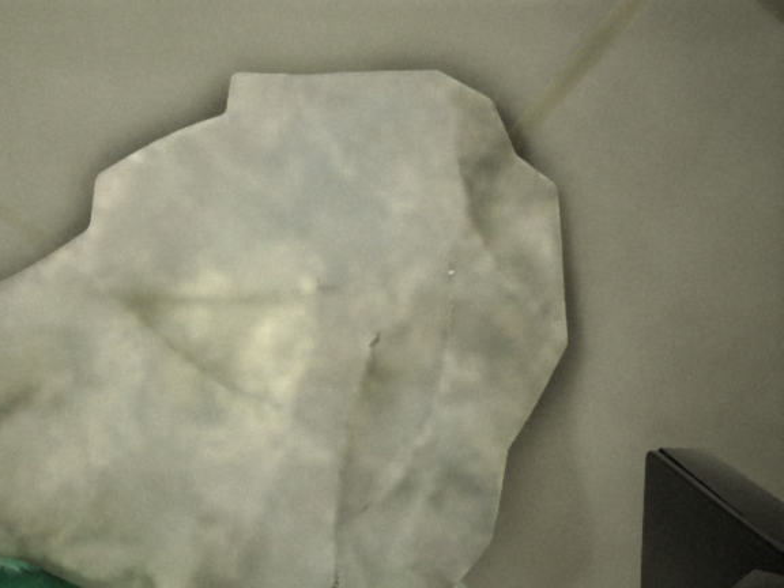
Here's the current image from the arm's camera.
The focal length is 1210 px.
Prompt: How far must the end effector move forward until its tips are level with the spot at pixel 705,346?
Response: 56 mm.

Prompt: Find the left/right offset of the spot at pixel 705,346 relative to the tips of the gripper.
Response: Right: 75 mm.

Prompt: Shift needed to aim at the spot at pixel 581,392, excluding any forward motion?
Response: Right: 54 mm and up: 1 mm.

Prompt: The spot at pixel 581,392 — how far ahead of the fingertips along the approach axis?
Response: 56 mm.

